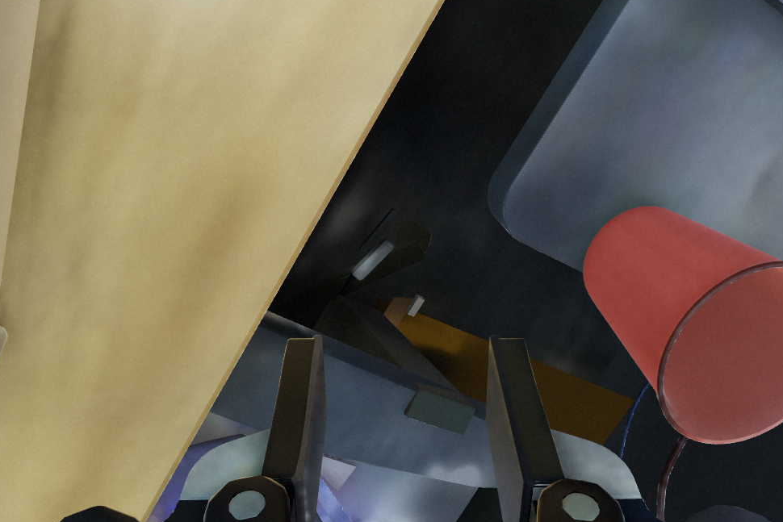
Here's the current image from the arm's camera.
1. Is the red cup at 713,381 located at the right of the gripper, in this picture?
yep
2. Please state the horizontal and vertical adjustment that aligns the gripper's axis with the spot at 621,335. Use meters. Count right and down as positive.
[0.093, 0.080]
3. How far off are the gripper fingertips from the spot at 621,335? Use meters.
0.179
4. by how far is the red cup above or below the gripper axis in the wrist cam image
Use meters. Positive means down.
0.102
